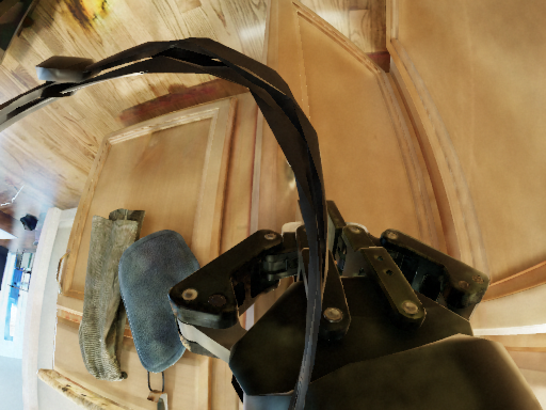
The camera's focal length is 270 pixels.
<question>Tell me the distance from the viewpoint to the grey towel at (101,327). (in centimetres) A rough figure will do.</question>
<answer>39 centimeters</answer>
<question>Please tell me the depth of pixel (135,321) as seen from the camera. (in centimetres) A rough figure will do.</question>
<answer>37 centimeters</answer>
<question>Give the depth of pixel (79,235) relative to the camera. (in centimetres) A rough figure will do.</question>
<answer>58 centimeters</answer>
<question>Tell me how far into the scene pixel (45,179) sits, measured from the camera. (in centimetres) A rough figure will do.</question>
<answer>124 centimeters</answer>
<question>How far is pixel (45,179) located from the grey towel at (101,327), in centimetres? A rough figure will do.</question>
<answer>145 centimeters</answer>
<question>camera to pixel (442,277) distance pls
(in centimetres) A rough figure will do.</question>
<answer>10 centimeters</answer>
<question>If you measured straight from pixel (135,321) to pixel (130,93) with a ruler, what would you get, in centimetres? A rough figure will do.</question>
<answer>73 centimeters</answer>
